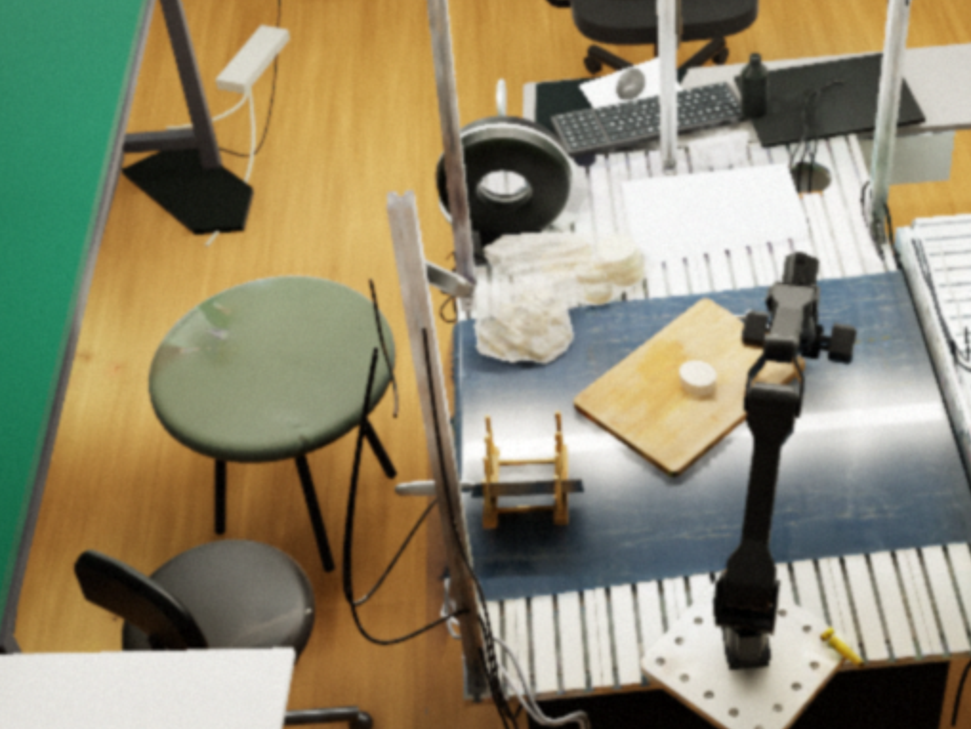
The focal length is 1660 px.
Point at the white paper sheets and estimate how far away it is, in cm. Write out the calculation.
Pixel: (659, 226)
Opposite edges: (628, 218), (796, 193)
Apparent size = √((796 - 628)² + (218 - 193)²) = 170 px
Physical size ≈ 33.0 cm
Depth = focal length × physical size / apparent size = 1660 × 33.0 / 170 = 322.2 cm
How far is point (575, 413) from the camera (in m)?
2.77
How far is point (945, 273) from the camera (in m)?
2.91
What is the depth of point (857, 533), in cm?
256.8
